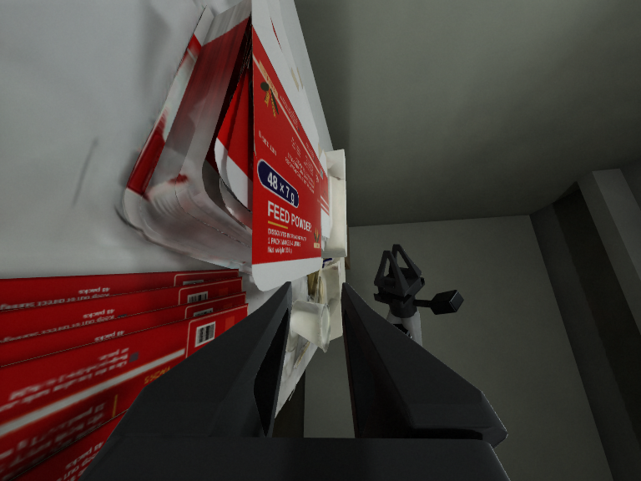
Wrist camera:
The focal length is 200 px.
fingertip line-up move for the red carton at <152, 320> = Left: 0.12 metres and down: 0.04 metres.
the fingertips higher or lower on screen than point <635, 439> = Higher.
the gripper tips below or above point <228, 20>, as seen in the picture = Below.
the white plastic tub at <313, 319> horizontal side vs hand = Left.
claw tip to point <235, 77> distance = 0.21 metres.
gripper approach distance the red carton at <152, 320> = 0.01 metres.
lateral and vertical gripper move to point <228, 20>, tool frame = Left: 0.10 metres and up: 0.19 metres.
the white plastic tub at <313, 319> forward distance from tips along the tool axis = 0.18 metres.
